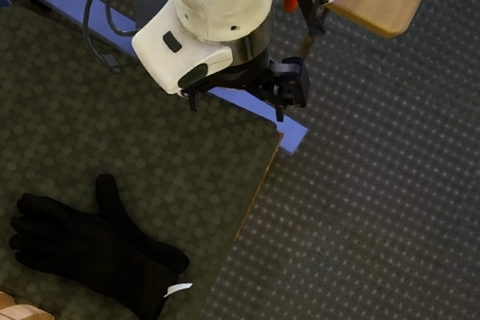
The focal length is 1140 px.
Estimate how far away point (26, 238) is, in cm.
158.8
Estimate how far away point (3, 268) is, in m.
1.623
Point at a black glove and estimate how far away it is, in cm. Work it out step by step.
Position in the image: (118, 252)
Endpoints: (22, 197), (179, 274)
Span in pixels = √((179 - 22)² + (274 - 197)²) = 175 px
Physical span ≈ 24.5 cm
Distance from the camera = focal length × physical span / span in pixels = 1140 × 24.5 / 175 = 159.6 cm
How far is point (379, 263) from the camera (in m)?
2.387
